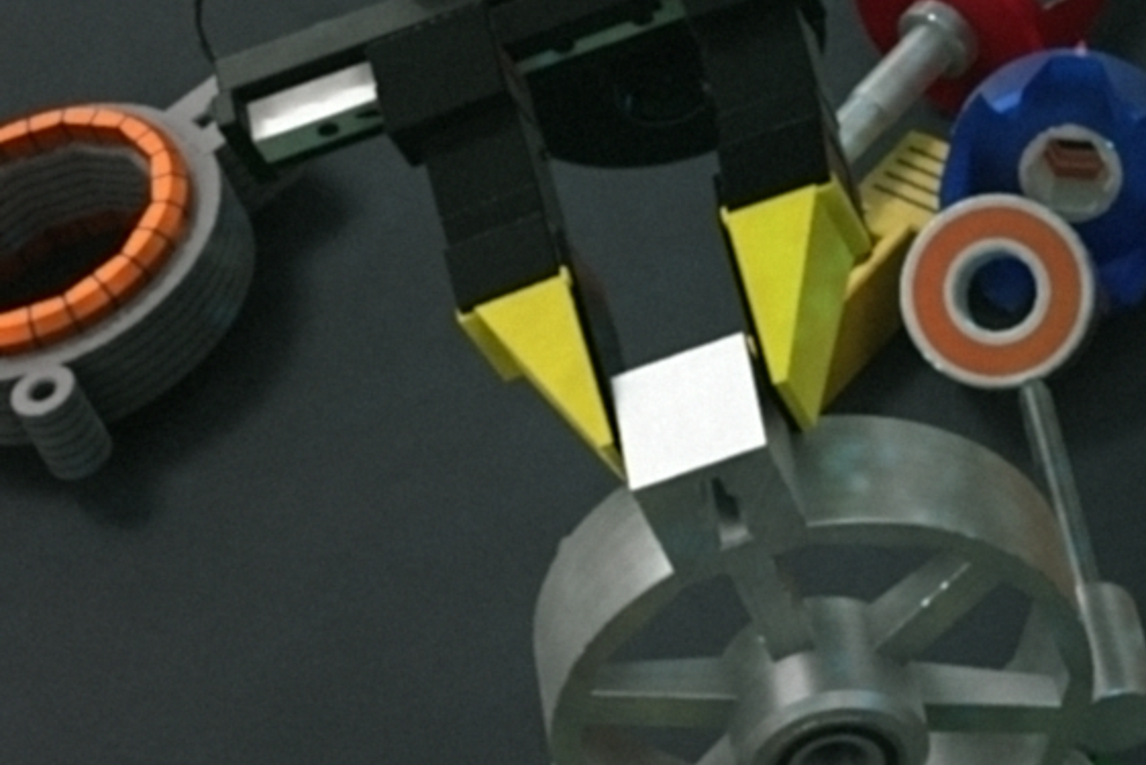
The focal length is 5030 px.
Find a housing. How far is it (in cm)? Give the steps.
Position in the image: (837, 729)
Edges: (538, 599), (1131, 599)
Span in the image = 1131 − 538 = 593 px
Actual span ≈ 10.9 cm
Depth = focal length × actual span ÷ span in the image = 5030 × 10.9 ÷ 593 = 92.5 cm
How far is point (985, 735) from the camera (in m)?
0.910
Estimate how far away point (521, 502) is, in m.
1.180
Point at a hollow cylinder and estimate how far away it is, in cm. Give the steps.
Position in the image: (977, 362)
Edges: (929, 223), (1071, 364)
Span in the image = √((1071 − 929)² + (364 − 223)²) = 200 px
Actual span ≈ 4.5 cm
Depth = focal length × actual span ÷ span in the image = 5030 × 4.5 ÷ 200 = 113.2 cm
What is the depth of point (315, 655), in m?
1.162
